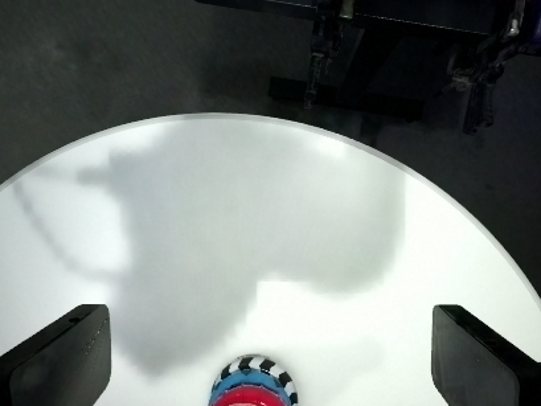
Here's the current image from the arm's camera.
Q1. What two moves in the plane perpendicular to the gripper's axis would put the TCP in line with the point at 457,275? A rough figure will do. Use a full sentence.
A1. The in-plane displacement from the gripper axis to the point at 457,275 amounts to 21 centimetres to the right and 8 centimetres down.

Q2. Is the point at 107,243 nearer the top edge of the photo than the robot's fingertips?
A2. Yes.

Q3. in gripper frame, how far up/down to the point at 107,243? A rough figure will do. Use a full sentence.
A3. The up/down move of the end effector in its own frame that lines it up with the point at 107,243 is 5 centimetres down.

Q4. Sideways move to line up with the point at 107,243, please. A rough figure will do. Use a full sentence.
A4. Measured left/right from the fingertips, the point at 107,243 sits 21 centimetres to the left.

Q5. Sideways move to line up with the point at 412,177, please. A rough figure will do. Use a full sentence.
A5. Measured left/right from the fingertips, the point at 412,177 sits 16 centimetres to the right.

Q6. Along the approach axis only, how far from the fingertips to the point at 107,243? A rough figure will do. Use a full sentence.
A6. For the fingertips to be even with the point at 107,243, the arm must advance 36 centimetres.

